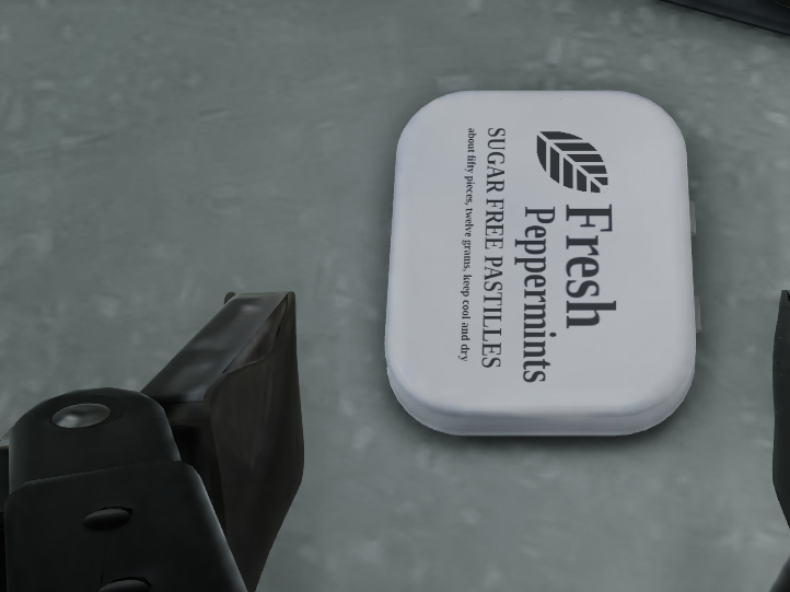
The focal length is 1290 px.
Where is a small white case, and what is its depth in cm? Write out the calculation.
Pixel: (595, 216)
Opposite edges: (389, 263), (692, 263)
Size in pixels = 692 - 389 = 303 px
Actual size ~ 4.8 cm
Depth = focal length * actual size / size in pixels = 1290 * 4.8 / 303 = 20.4 cm
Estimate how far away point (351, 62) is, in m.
0.240
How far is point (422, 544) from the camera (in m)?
0.201
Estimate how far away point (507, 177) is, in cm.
21.2
